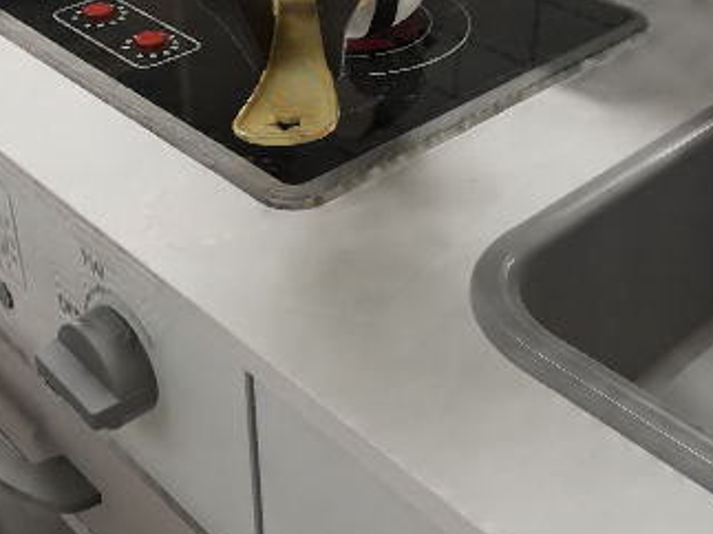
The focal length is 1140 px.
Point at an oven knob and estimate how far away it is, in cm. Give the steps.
Position in the image: (113, 358)
Opposite edges: (62, 324), (145, 414)
Span in pixels = sqrt((145 - 62)^2 + (414 - 324)^2) = 122 px
Actual span: about 3.9 cm
Depth = focal length * actual span / span in pixels = 1140 * 3.9 / 122 = 36.4 cm
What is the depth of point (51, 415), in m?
0.45
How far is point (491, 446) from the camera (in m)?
0.26
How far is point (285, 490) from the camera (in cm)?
31.9
